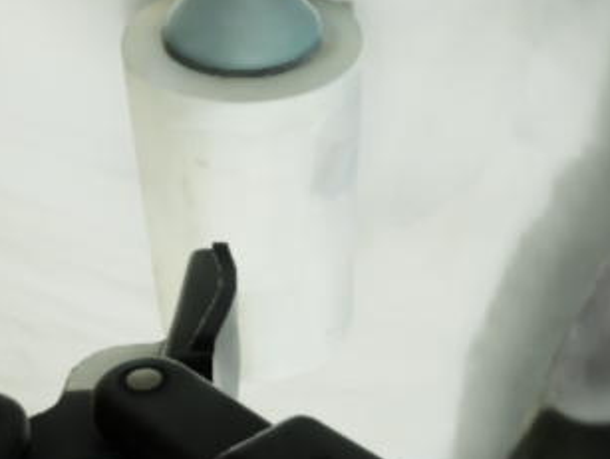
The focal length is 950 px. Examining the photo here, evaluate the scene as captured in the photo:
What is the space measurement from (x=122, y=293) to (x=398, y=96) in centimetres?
14.2

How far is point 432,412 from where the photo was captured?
1.249 feet

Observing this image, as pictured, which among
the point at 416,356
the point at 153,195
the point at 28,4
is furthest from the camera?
the point at 416,356

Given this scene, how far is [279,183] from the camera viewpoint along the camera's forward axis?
0.24 metres

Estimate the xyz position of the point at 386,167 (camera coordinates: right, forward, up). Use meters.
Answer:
(0.026, 0.297, 0.019)

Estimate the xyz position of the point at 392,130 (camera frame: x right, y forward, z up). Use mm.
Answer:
(26, 287, 30)

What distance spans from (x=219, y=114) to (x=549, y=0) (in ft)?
0.31

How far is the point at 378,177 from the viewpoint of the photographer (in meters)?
0.30

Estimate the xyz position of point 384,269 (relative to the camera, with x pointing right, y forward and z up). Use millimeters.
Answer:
(27, 329, -14)

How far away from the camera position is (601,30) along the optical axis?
0.25 m

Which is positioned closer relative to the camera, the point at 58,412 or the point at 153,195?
the point at 58,412

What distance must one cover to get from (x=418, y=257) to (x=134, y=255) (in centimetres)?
10.2

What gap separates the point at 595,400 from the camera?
0.858 feet

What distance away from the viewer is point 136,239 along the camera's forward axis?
0.34 m

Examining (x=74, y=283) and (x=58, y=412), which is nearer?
(x=58, y=412)

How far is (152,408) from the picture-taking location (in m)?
0.10

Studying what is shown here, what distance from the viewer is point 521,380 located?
359mm

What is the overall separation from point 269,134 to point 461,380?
0.17 metres

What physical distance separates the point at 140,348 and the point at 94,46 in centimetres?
17.7

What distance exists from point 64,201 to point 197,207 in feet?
0.35

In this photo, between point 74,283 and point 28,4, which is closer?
point 28,4

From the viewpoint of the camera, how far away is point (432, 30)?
0.26m

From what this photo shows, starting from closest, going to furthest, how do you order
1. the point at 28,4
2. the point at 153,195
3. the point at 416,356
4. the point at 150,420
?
the point at 150,420
the point at 153,195
the point at 28,4
the point at 416,356
